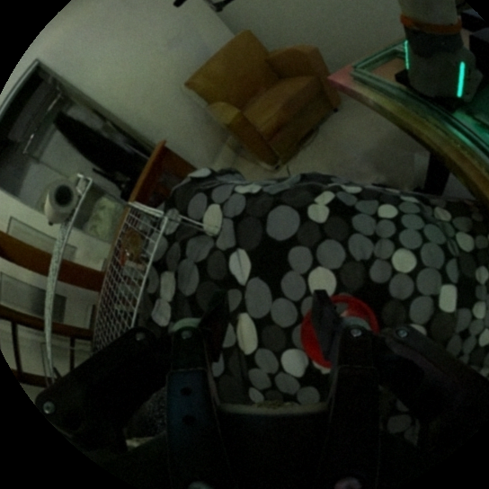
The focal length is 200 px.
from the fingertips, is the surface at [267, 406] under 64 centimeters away yes
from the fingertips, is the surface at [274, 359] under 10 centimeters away no
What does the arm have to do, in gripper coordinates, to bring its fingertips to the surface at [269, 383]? right 0.1 centimeters, down 29.2 centimeters, forward 14.8 centimeters
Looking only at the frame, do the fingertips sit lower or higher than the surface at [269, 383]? higher
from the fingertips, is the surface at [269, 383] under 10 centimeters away no
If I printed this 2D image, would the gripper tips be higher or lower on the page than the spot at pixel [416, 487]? higher
